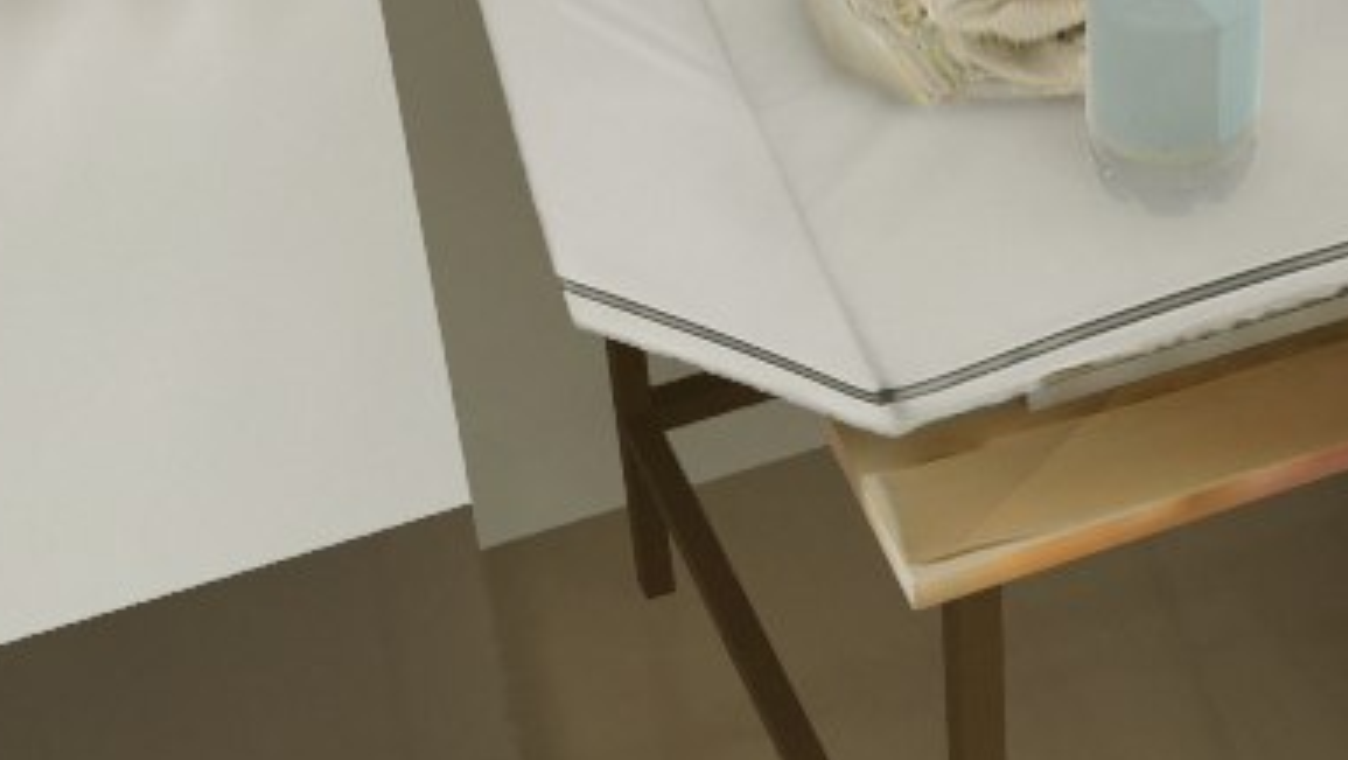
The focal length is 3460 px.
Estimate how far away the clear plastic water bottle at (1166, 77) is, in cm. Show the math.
Physical size: about 8.0 cm
Opposite edges: (1086, 77), (1260, 77)
Apparent size = 1260 - 1086 = 174 px
Distance = focal length * physical size / apparent size = 3460 * 8.0 / 174 = 159.1 cm
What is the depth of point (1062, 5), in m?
1.730
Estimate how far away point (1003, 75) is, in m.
1.731
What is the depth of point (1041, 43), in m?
1.735
